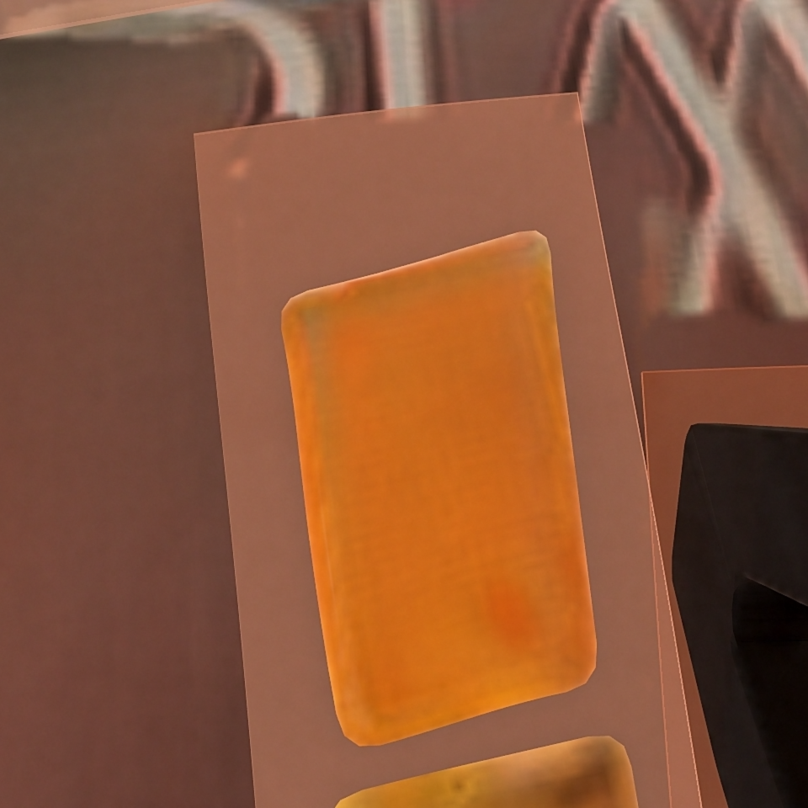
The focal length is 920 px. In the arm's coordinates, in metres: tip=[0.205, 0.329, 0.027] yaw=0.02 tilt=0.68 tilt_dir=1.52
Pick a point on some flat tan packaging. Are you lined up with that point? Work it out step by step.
Flat tan packaging: at (408, 626)
Spot straight below the gripper: (320, 567)
Gap right in the image ≈ 0.011 m
Gap up in the image ≈ -0.007 m
Image right, in the arm's axes = (cos(yaw), sin(yaw)) = (cos(0.02), sin(0.02)) = (1.000, 0.020)
Image up, in the arm's axes = (-sin(yaw), cos(yaw)) = (-0.020, 1.000)
Move = gap right * image right + gap up * image up = 0.011 * (1.000, 0.020) + (-0.007) * (-0.020, 1.000) = (0.011, -0.007) m
Target = tip + move = (0.205, 0.329) + (0.011, -0.007) = (0.216, 0.322) m
Length of the move = sqrt(0.011^2 + (-0.007)^2) = 0.013 m
Lined up (within 0.02 m)? 0.013 < 0.02, so yes
